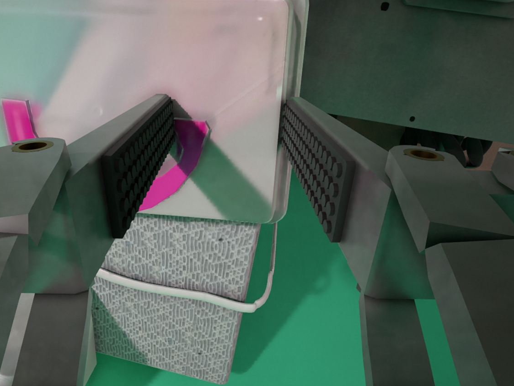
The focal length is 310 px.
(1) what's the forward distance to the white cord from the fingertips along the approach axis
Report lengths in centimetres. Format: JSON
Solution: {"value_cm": 2.3}
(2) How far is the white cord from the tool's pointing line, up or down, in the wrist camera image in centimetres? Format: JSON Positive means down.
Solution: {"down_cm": 13.2}
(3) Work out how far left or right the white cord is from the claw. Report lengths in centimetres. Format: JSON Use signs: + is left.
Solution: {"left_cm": -0.3}
